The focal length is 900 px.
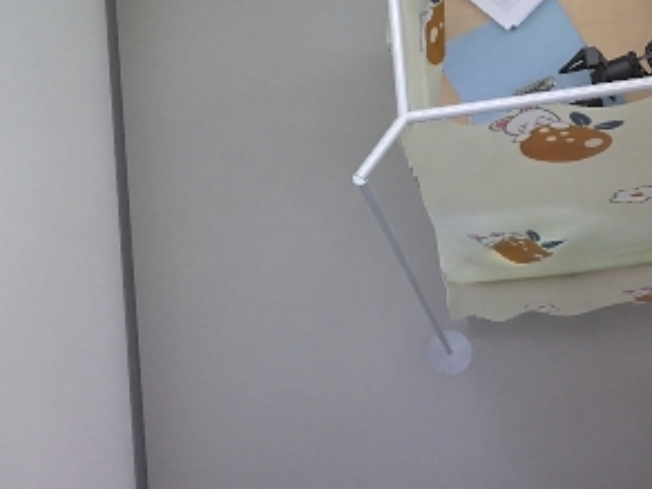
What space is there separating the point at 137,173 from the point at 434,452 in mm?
1428

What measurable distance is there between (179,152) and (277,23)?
1.945 ft

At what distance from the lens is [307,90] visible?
3178 millimetres

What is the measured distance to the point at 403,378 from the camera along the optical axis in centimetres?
284.3

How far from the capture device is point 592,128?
1307mm

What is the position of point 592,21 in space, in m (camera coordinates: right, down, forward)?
(0.651, -0.546, 2.238)

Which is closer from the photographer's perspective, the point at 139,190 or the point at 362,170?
the point at 362,170

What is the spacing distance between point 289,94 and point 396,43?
6.262ft

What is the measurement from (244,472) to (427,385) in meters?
0.647

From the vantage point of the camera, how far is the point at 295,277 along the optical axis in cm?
300.3

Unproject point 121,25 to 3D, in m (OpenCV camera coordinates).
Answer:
(-0.782, -0.837, 3.414)

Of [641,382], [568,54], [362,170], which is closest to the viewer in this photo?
[362,170]

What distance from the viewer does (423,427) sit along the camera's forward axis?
2791mm

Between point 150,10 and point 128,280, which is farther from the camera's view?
point 150,10

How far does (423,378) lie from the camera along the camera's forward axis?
9.287 feet

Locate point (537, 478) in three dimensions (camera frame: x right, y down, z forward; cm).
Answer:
(62.1, 69.2, 268.6)

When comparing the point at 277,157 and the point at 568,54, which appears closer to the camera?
the point at 568,54

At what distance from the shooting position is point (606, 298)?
2362 mm

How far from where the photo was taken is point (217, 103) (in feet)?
10.624

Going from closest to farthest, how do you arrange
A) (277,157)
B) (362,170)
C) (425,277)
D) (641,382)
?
(362,170)
(641,382)
(425,277)
(277,157)

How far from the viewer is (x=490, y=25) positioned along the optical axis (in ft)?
7.512

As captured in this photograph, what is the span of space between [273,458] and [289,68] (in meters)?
1.360

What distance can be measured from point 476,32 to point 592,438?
124.1 centimetres
